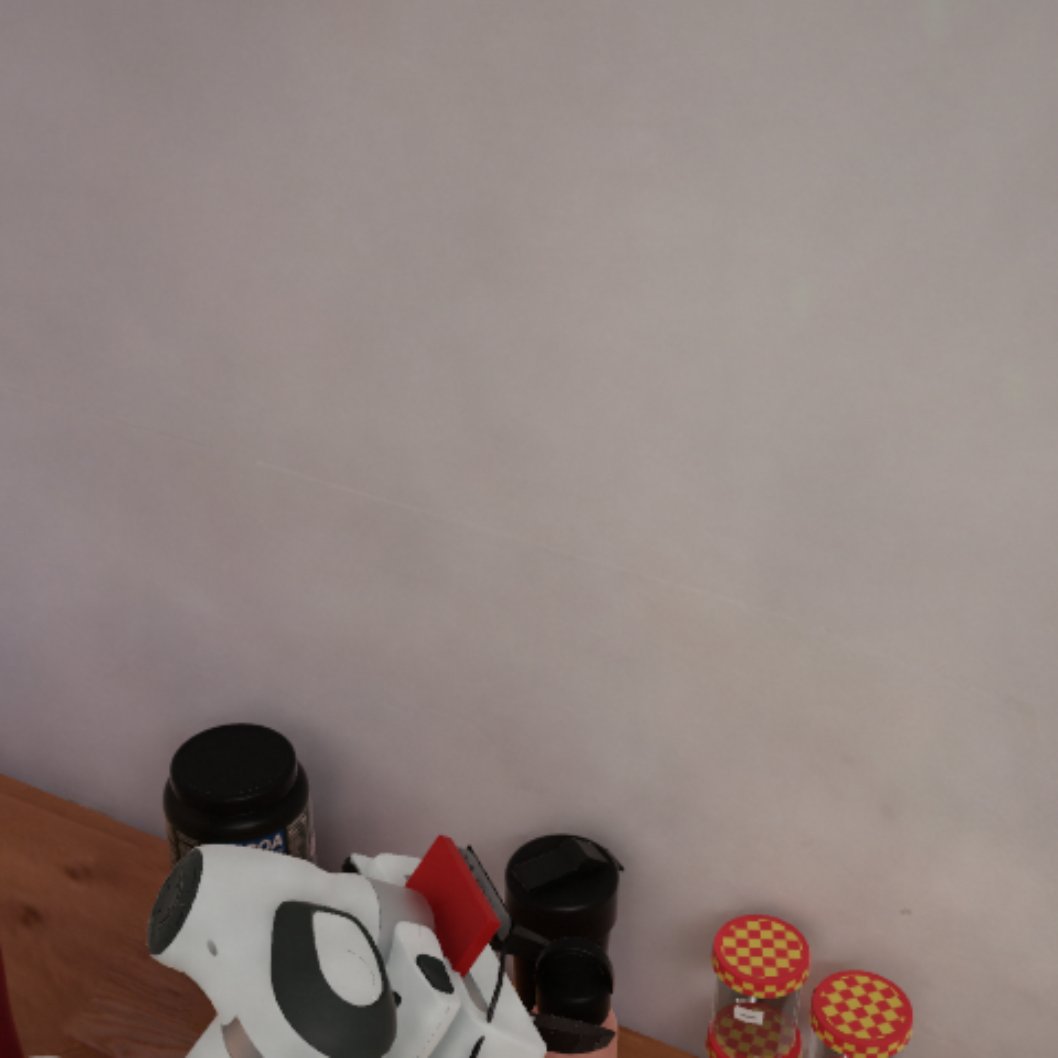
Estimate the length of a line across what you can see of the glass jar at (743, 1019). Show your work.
Physical span ≈ 6.6 cm
Edges: (712, 1015), (795, 1026)
Apparent span = sqrt((795 - 712)^2 + (1026 - 1015)^2) = 84 px
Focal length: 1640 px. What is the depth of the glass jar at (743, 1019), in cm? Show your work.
Distance from the camera = focal length * physical span / apparent span = 1640 * 6.6 / 84 = 128.9 cm
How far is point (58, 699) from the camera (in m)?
1.678
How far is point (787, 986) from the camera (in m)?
1.267
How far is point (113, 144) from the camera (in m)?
1.307
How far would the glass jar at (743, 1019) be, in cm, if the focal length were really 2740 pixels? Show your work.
Distance from the camera = focal length * physical span / apparent span = 2740 * 6.6 / 84 = 215.3 cm
